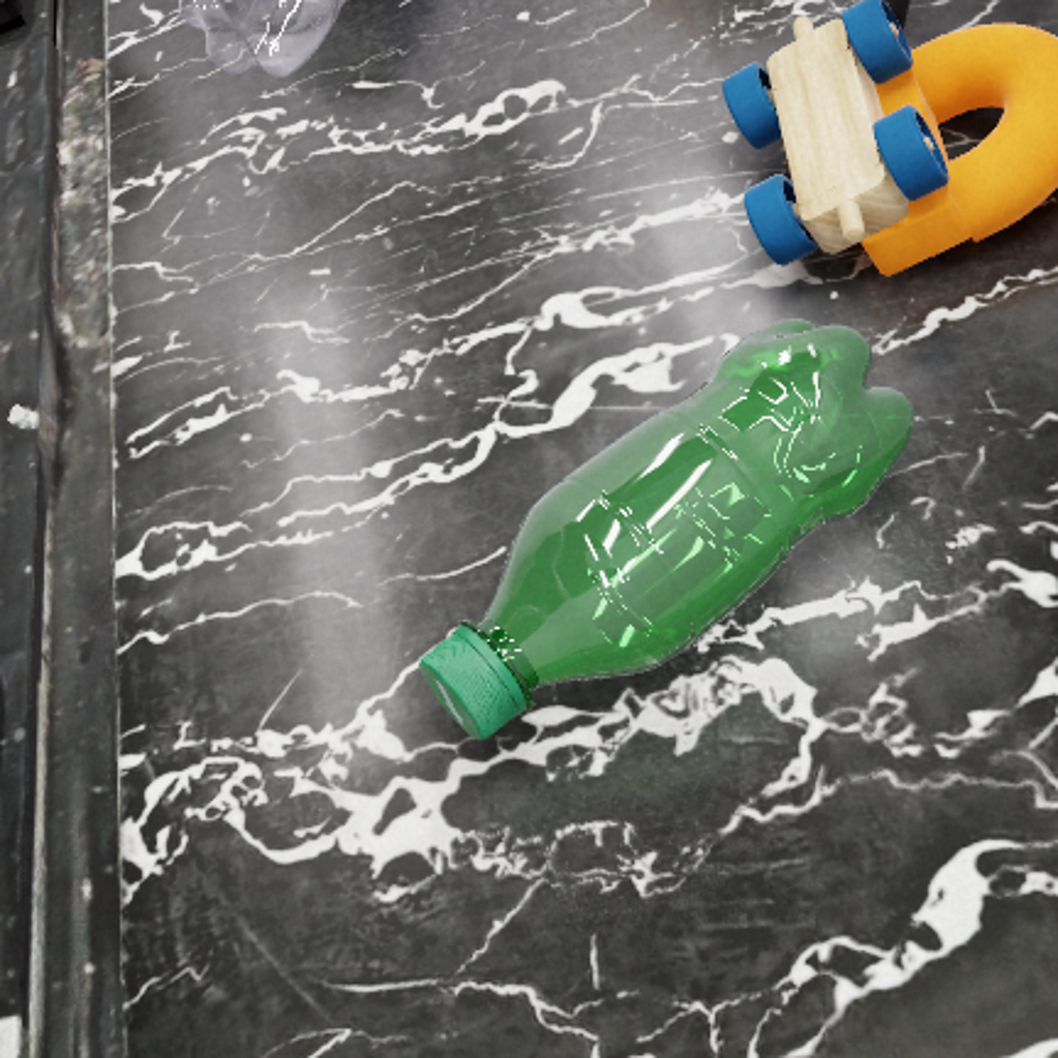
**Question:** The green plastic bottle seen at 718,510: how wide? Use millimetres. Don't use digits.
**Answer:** fifty-nine millimetres

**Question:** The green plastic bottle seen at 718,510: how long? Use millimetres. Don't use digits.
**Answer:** one hundred forty millimetres

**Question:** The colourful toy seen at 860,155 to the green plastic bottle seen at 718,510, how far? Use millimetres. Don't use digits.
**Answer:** one hundred sixty-two millimetres

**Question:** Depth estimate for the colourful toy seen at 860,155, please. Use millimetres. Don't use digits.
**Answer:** five hundred seventy-two millimetres

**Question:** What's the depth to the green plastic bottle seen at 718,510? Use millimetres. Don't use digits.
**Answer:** four hundred eighty-four millimetres

